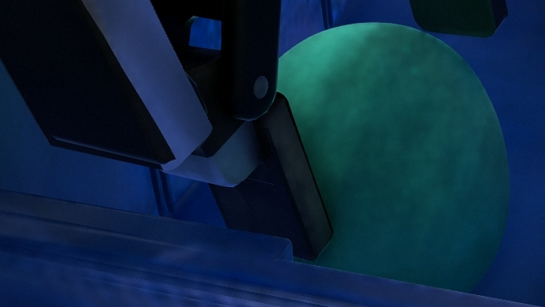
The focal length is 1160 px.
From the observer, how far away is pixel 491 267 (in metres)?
0.28

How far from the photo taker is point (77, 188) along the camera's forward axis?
264mm

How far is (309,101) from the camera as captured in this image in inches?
9.23

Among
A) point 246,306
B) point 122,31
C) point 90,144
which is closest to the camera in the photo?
point 246,306

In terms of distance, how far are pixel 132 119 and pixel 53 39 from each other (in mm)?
17

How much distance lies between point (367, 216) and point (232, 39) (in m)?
0.05

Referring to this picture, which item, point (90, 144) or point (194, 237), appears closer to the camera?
point (194, 237)

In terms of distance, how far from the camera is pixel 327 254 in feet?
0.76

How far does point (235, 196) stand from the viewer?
226mm

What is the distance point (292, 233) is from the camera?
0.22m

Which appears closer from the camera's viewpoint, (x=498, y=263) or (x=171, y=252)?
(x=171, y=252)

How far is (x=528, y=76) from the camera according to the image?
1.204 feet

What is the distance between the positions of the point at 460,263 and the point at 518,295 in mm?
40

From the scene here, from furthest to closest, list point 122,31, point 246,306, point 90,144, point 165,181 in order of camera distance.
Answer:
point 165,181 > point 90,144 > point 122,31 > point 246,306

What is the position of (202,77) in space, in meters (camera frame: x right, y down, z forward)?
(-0.012, -0.013, 0.194)

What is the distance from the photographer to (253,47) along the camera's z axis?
0.641ft

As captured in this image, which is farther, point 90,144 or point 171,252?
point 90,144

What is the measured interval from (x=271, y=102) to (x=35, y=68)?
42mm

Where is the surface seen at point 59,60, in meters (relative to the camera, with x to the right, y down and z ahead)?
(-0.032, -0.014, 0.178)

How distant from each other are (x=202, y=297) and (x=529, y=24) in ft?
0.91

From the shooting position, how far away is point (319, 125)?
0.758ft

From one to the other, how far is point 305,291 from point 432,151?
0.288ft

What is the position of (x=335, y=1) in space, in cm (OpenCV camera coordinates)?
(2.2, -5.4, 40.9)
